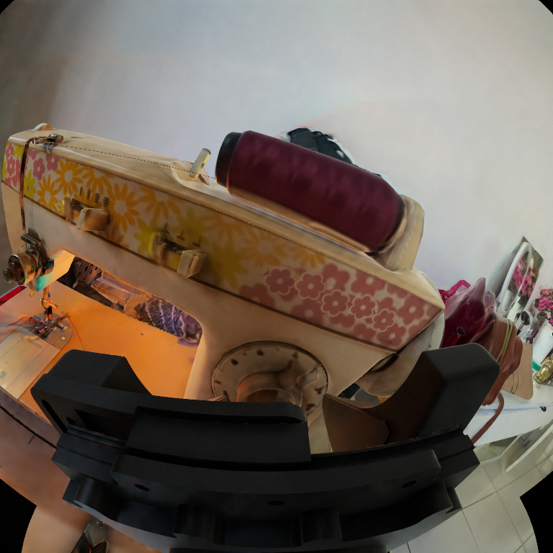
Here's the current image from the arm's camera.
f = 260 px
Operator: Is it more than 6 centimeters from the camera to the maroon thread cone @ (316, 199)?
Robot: Yes.
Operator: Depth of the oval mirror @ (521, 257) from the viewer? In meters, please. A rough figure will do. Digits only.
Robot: 0.45
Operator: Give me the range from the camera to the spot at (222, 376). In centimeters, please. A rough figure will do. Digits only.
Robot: 16
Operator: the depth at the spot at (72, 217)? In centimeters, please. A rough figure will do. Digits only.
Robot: 13
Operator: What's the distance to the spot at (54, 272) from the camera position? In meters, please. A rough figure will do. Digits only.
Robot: 0.18
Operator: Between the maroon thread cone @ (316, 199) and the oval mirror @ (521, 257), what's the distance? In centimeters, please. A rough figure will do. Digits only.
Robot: 66
